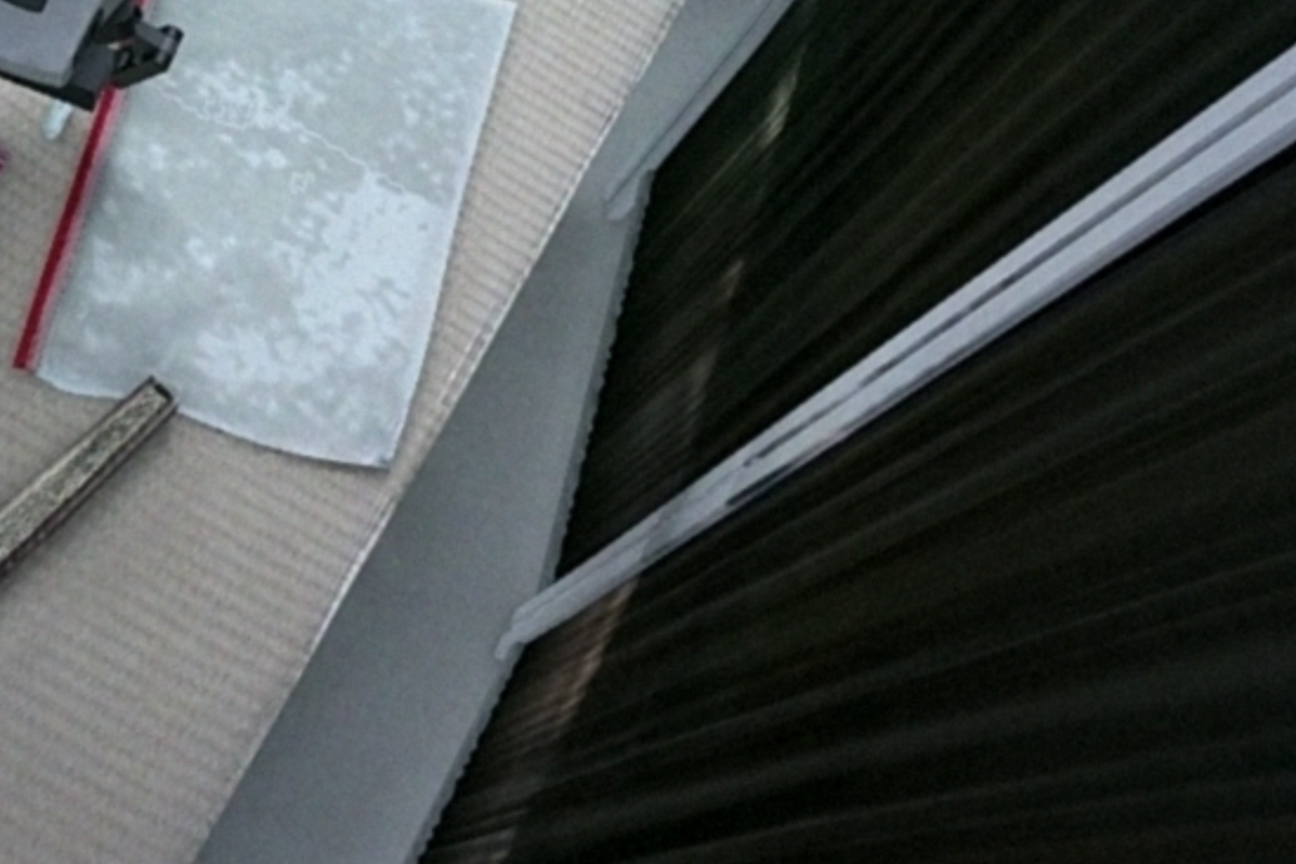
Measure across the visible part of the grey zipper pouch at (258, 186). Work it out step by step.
Physical size ~ 23.0 cm
Endpoints: (89, 134), (450, 246)
Apparent size = sqrt((450 - 89)**2 + (246 - 134)**2) = 378 px
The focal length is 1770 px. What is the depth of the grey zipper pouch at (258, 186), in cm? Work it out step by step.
Distance from the camera = focal length * physical size / apparent size = 1770 * 23.0 / 378 = 107.7 cm
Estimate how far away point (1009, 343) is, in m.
0.90
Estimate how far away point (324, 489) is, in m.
1.05
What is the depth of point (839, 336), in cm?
118.2
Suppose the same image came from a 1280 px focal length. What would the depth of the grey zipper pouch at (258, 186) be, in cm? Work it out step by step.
Distance from the camera = focal length * physical size / apparent size = 1280 * 23.0 / 378 = 77.9 cm
